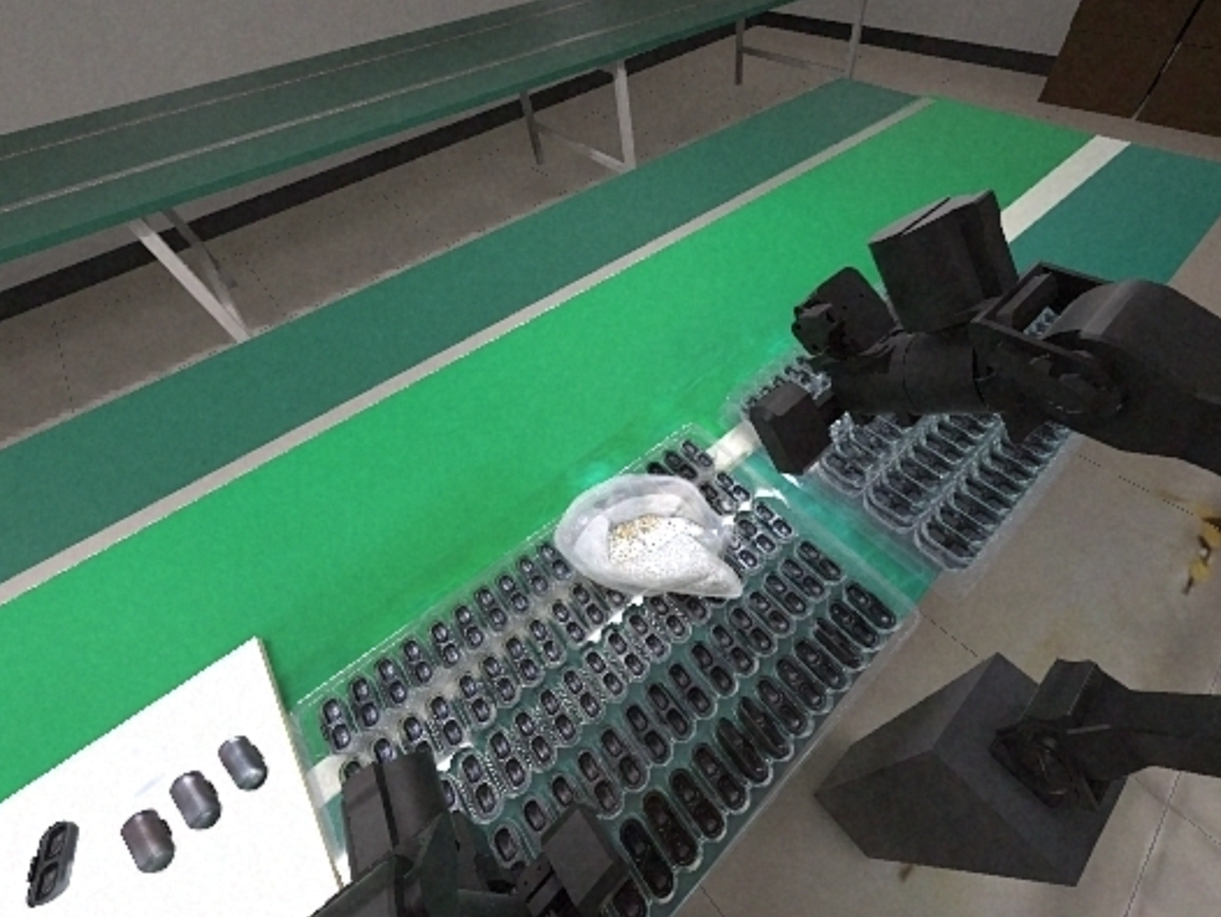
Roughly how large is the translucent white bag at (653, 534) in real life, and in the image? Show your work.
Physical size ≈ 21.4 cm
Edges: (555, 532), (731, 537)
Size in the image = √((731 − 555)² + (537 − 532)²) = 176 px
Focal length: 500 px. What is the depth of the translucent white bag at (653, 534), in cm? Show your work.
Depth = focal length × physical size ÷ size in the image = 500 × 21.4 ÷ 176 = 60.8 cm
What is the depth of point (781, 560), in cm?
63.3
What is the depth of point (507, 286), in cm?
106.8
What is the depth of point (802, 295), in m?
0.994
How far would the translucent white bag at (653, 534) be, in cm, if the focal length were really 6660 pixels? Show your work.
Depth = focal length × physical size ÷ size in the image = 6660 × 21.4 ÷ 176 = 809.8 cm
